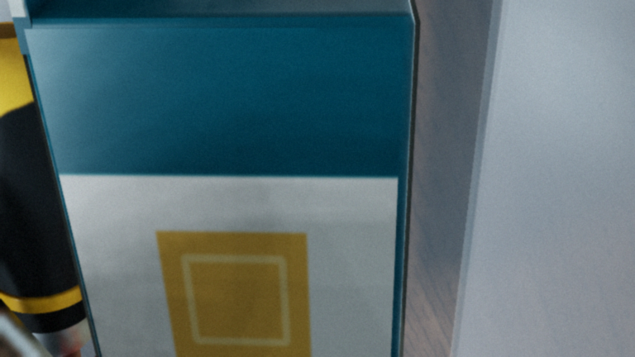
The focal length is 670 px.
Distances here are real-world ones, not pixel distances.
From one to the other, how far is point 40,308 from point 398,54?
5.96 inches

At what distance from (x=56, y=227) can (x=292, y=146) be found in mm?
130

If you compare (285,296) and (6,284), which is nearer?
(285,296)

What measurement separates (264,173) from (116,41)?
0.010 meters

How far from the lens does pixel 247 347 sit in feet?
0.143

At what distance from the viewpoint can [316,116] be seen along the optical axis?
35 millimetres

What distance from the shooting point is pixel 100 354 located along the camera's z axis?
0.045 meters

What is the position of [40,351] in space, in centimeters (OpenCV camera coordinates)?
(-6.4, 4.0, 15.6)

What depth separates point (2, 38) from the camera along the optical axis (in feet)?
0.444

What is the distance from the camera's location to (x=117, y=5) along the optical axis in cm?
3.5

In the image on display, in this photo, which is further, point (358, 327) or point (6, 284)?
point (6, 284)

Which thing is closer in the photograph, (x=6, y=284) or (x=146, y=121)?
(x=146, y=121)

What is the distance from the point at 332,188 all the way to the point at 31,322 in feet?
0.496

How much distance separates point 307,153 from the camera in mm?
36

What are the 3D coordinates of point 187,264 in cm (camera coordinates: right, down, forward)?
(-0.8, 0.5, 4.1)

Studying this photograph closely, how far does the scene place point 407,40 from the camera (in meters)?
0.033

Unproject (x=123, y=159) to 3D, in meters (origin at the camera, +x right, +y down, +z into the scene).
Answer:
(-0.011, -0.001, 0.037)

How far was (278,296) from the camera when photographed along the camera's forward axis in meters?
0.041

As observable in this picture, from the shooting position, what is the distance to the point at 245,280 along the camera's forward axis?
0.134 feet
